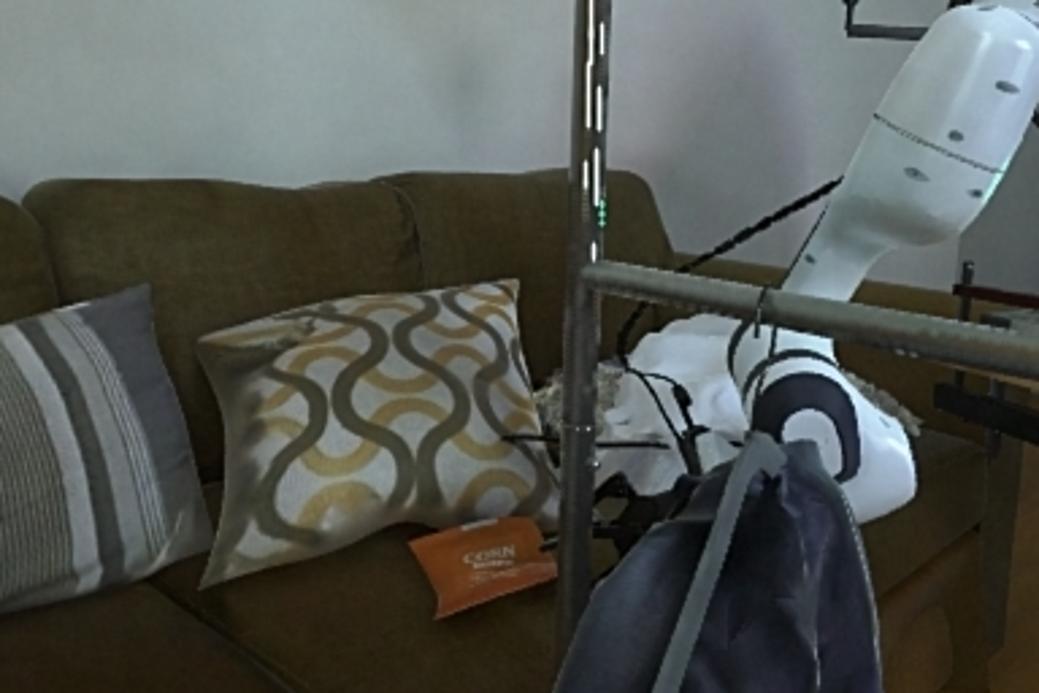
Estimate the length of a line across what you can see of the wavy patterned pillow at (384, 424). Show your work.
Real span ≈ 37.3 cm
Opposite edges: (225, 451), (535, 400)
Apparent span = sqrt((535 - 225)^2 + (451 - 400)^2) = 314 px
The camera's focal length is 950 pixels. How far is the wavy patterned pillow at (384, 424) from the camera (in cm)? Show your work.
Distance = focal length * real span / apparent span = 950 * 37.3 / 314 = 112.9 cm
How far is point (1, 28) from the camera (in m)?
1.370
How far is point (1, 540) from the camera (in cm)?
91.6
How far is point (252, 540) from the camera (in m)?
0.982
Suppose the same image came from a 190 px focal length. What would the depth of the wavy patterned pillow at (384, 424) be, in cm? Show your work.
Distance = focal length * real span / apparent span = 190 * 37.3 / 314 = 22.6 cm
